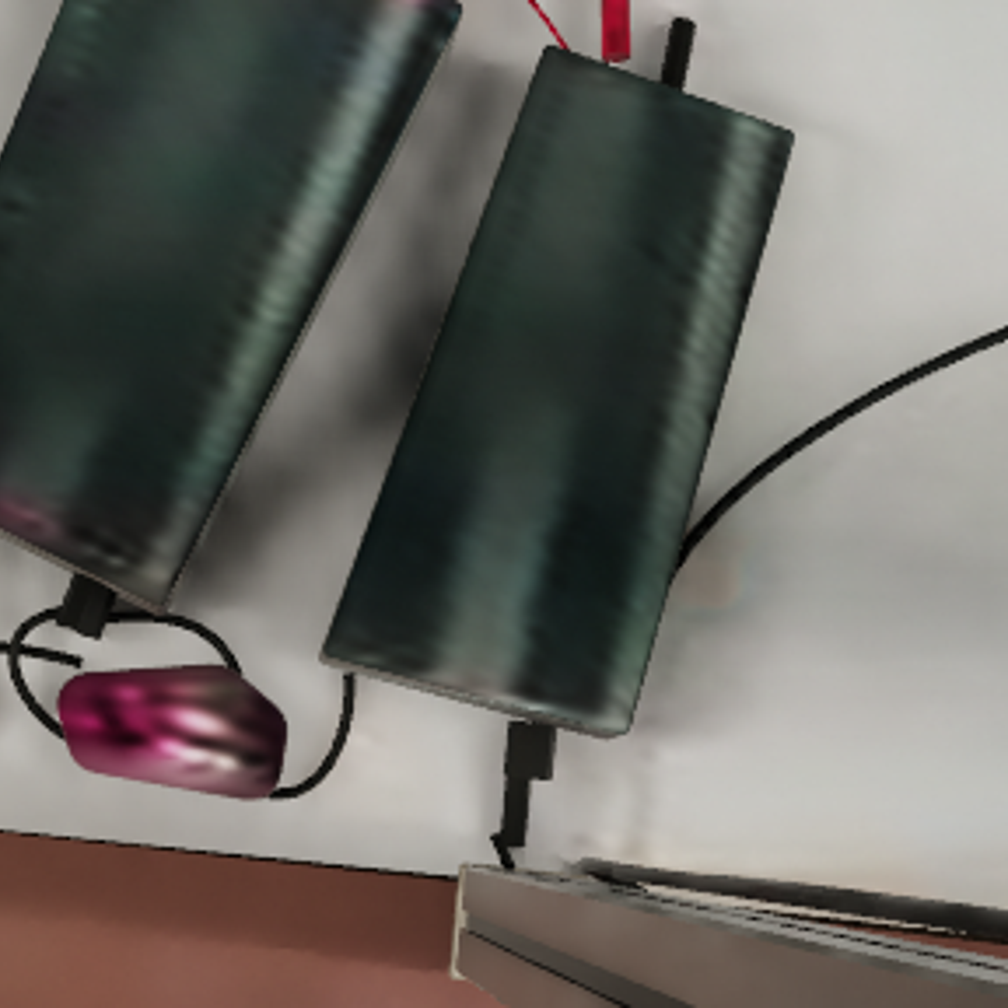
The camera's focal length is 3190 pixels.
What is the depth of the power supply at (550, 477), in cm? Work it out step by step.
Actual span ≈ 23.4 cm
Edge pixels: (470, 702), (688, 95)
Apparent span = √((688 − 470)² + (702 − 95)²) = 645 px
Depth = focal length × actual span / apparent span = 3190 × 23.4 / 645 = 115.7 cm
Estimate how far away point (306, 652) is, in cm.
119.4
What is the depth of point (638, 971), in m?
0.685
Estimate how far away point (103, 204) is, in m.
1.156
